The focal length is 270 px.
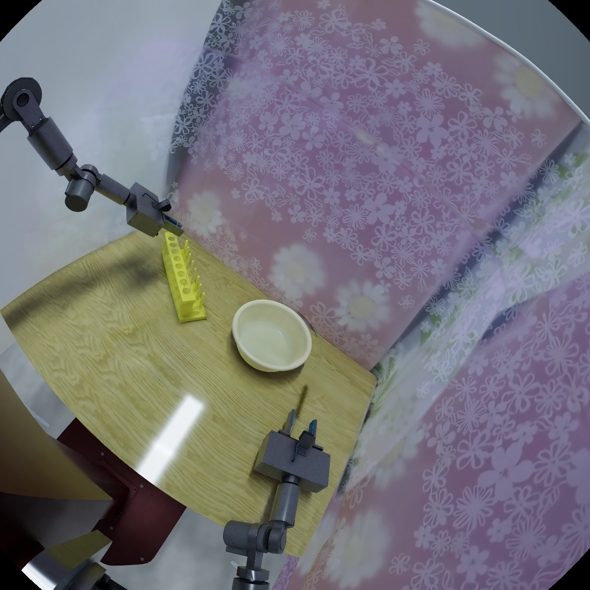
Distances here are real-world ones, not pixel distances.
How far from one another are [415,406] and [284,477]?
0.311 metres

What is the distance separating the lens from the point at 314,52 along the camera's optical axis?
0.462 meters

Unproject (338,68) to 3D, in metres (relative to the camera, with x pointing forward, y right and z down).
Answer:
(0.471, 0.102, -0.536)

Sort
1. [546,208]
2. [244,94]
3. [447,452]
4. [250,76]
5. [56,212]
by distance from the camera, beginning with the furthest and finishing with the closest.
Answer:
1. [244,94]
2. [250,76]
3. [56,212]
4. [546,208]
5. [447,452]

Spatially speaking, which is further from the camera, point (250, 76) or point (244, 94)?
point (244, 94)

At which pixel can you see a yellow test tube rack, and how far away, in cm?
(191, 308), 69.2 cm

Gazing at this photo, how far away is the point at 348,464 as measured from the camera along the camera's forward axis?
2.038ft

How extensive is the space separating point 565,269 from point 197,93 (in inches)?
38.57

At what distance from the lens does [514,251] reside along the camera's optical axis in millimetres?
481

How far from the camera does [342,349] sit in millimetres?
889

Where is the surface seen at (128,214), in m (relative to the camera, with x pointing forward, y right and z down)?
(0.519, -0.385, -0.186)

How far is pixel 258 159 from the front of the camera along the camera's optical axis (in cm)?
67.7

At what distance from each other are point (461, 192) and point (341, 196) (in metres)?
0.304

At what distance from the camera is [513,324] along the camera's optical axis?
35.7 centimetres

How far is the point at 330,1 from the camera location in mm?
362

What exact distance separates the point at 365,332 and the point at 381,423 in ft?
0.992

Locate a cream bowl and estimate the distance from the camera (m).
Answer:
(265, 330), 0.804 m

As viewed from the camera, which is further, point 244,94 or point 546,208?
point 244,94

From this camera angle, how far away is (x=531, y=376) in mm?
262
